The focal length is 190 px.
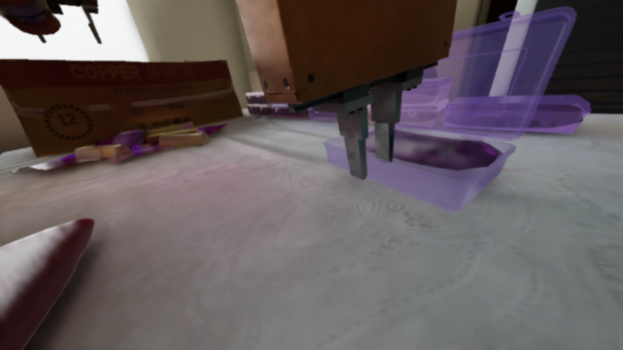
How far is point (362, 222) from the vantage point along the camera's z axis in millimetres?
143

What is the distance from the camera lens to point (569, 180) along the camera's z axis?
0.531 ft

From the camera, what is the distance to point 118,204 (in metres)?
0.20

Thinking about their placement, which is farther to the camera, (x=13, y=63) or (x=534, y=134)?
(x=13, y=63)

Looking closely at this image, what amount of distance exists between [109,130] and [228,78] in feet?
1.15

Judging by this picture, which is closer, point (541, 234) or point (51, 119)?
point (541, 234)

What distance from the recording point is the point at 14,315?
81 mm

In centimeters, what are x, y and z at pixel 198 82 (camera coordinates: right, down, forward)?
(-32.6, -26.8, 55.5)

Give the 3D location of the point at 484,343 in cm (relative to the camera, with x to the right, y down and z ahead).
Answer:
(6.6, 6.5, 7.4)

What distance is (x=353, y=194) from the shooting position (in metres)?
0.18

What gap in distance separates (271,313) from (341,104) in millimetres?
121

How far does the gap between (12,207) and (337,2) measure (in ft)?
1.29

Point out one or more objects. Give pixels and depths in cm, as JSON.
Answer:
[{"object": "purple foil sheet", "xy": [145, 147], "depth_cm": 41.0}, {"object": "brown cardboard box", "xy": [48, 107], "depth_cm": 39.6}, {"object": "plain wooden block", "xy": [170, 138], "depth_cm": 39.3}, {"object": "shiny purple packet", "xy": [464, 151], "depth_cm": 16.2}]

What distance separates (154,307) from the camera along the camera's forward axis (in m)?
0.10

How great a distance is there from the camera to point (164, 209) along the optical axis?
0.19 meters

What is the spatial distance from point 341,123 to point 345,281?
113mm

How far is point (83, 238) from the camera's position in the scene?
132 millimetres

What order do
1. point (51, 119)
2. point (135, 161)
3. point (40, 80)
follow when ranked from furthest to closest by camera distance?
point (51, 119)
point (40, 80)
point (135, 161)
